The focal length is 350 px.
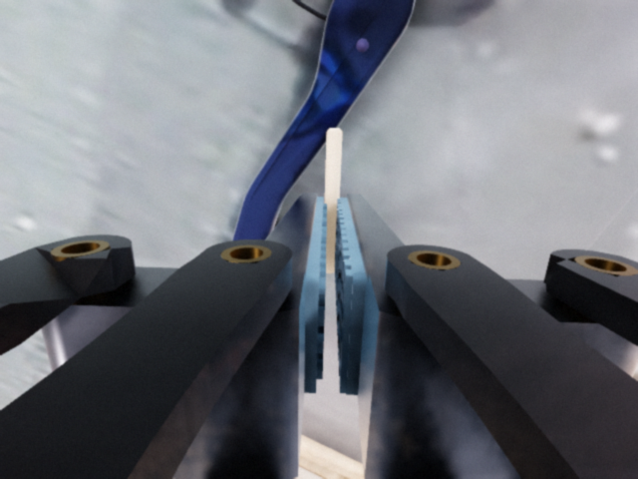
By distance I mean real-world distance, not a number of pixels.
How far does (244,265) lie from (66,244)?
2.4 centimetres

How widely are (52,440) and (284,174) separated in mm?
107

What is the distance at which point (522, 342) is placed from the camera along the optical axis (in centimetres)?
2.7

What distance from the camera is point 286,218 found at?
0.080 meters

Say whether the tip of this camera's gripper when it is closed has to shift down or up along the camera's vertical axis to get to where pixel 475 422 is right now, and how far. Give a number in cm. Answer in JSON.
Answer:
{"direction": "down", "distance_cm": 2.4}

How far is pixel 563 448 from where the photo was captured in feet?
0.059

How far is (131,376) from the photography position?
0.022 m

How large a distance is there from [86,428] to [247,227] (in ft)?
0.364

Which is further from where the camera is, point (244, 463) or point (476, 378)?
point (244, 463)

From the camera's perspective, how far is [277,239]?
2.58 inches

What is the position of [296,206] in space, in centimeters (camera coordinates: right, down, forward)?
(-0.6, -0.9, 9.1)

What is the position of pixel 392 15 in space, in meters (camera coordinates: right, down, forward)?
(0.022, -0.067, 0.106)

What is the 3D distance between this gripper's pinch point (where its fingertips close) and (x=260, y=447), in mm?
72

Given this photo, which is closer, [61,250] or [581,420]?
[581,420]

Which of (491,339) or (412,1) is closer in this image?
(491,339)

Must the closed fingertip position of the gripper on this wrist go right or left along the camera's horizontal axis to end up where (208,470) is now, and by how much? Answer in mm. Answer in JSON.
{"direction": "left", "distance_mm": 18}

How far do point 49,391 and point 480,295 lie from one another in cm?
3.4

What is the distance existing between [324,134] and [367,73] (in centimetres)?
2.2

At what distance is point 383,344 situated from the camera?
0.041m

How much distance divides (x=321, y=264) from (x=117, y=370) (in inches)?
1.67

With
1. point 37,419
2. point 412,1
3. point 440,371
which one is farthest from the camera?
point 412,1

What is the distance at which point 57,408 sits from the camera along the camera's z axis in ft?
0.064

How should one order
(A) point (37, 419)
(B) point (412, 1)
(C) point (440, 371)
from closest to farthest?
(A) point (37, 419) < (C) point (440, 371) < (B) point (412, 1)

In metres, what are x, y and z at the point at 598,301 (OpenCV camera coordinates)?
(0.029, 0.007, 0.037)

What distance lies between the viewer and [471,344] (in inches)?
1.03

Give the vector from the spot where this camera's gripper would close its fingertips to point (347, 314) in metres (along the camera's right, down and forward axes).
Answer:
(0.001, 0.014, -0.055)

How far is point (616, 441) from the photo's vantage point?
0.018m
